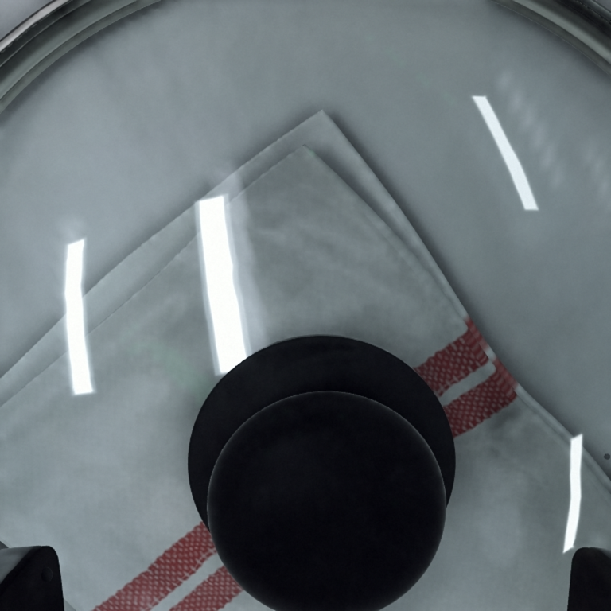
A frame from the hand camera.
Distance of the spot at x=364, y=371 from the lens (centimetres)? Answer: 11.8
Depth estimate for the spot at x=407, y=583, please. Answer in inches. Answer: 4.1
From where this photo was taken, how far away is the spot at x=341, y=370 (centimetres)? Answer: 11.8
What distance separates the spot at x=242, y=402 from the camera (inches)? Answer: 4.7
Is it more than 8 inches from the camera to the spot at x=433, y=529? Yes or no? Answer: No.
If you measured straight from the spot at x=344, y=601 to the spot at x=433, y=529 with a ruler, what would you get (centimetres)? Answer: 2.1
